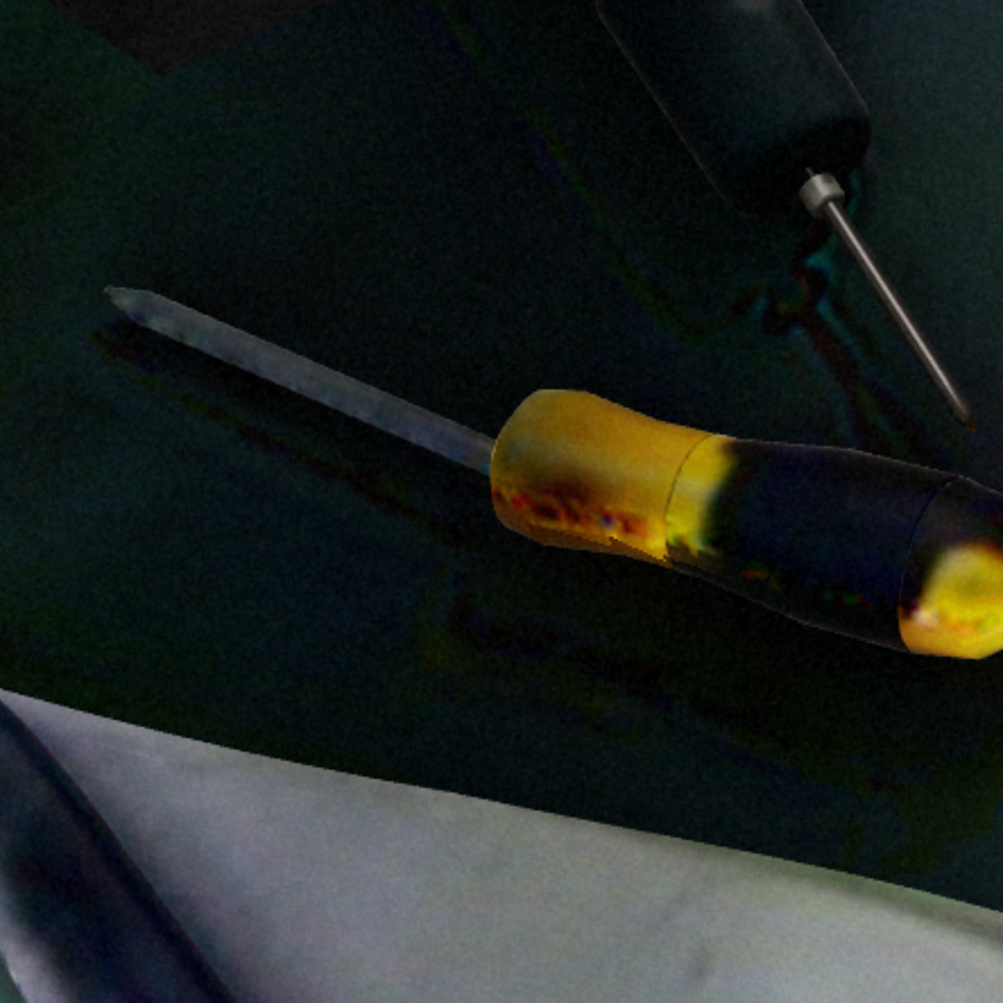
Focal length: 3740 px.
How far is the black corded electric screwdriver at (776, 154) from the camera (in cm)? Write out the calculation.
Actual size ≈ 2.9 cm
Edge pixels: (720, 195), (858, 95)
Size in the image = sqrt((858 - 720)^2 + (195 - 95)^2) = 170 px
Depth = focal length * actual size / size in the image = 3740 * 2.9 / 170 = 63.8 cm
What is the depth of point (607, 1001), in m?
0.59
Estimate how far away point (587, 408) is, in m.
0.63
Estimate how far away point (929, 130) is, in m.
0.65
